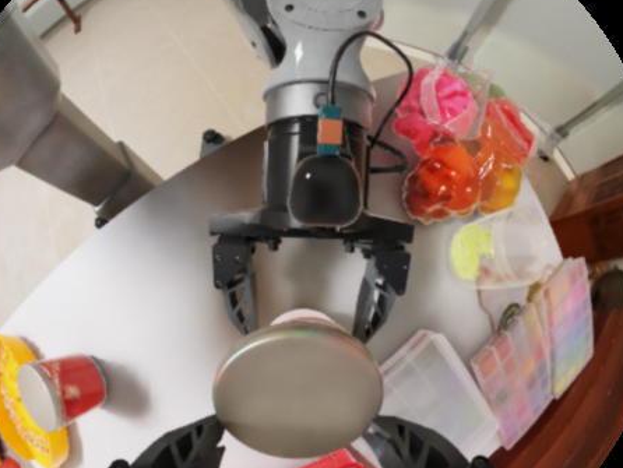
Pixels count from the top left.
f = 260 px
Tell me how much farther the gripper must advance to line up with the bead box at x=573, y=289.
11.7 cm.
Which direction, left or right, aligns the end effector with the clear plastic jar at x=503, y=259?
Right.
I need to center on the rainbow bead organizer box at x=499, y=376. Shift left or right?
Right.
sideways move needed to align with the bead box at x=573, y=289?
Right 42.4 cm.
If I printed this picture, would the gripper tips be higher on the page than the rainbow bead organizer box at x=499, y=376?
No.
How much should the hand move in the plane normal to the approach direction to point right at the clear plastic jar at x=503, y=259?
Right 18.7 cm and up 7.6 cm.
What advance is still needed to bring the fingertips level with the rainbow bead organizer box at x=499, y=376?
11.1 cm.
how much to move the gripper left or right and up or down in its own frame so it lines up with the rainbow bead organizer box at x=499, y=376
Right 26.0 cm and down 8.2 cm.
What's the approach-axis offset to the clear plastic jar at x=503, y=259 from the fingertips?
7.7 cm.
